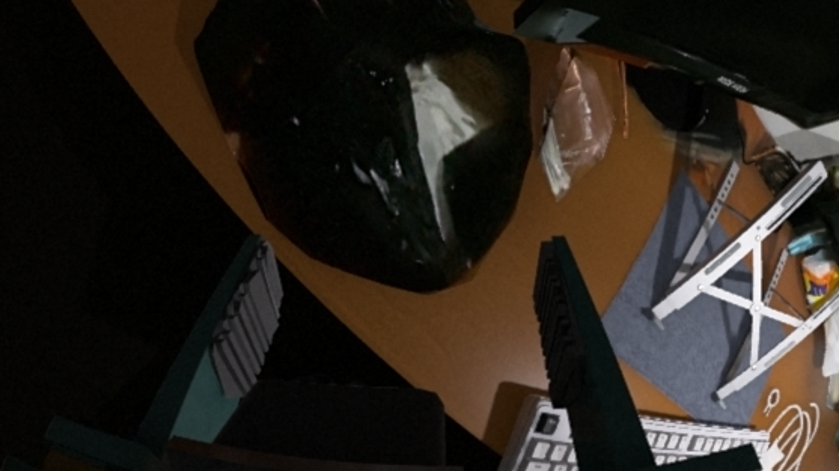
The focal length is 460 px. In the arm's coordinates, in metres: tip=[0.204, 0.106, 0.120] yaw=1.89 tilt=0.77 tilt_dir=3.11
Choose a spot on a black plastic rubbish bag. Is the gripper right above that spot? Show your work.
Black plastic rubbish bag: at (357, 176)
Going straight down, the gripper lands at: (340, 265)
Error right in the picture ≈ 0.009 m
Error up in the picture ≈ 0.062 m
Picture right, in the arm's axes = (cos(yaw), sin(yaw)) = (cos(1.89), sin(1.89)) = (-0.314, 0.949)
Picture up, in the arm's axes = (-sin(yaw), cos(yaw)) = (-0.949, -0.314)
Move = error right * picture right + error up * picture up = 0.009 * (-0.314, 0.949) + 0.062 * (-0.949, -0.314) = (-0.062, -0.011) m
Goal = tip + move = (0.204, 0.106) + (-0.062, -0.011) = (0.142, 0.095) m
Distance to move = sqrt((-0.062)^2 + (-0.011)^2) = 0.063 m
Lined up (within 0.02 m)? 0.063 >= 0.02, so no
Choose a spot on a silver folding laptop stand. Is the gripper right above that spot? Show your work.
Silver folding laptop stand: at (750, 233)
Going straight down, the gripper lands at: (340, 265)
Error right in the picture ≈ 0.392 m
Error up in the picture ≈ 0.021 m
Picture right, in the arm's axes = (cos(yaw), sin(yaw)) = (cos(1.89), sin(1.89)) = (-0.314, 0.949)
Picture up, in the arm's axes = (-sin(yaw), cos(yaw)) = (-0.949, -0.314)
Move = error right * picture right + error up * picture up = 0.392 * (-0.314, 0.949) + 0.021 * (-0.949, -0.314) = (-0.143, 0.365) m
Goal = tip + move = (0.204, 0.106) + (-0.143, 0.365) = (0.061, 0.471) m
Distance to move = sqrt((-0.143)^2 + 0.365^2) = 0.392 m
Lined up (within 0.02 m)? 0.392 >= 0.02, so no
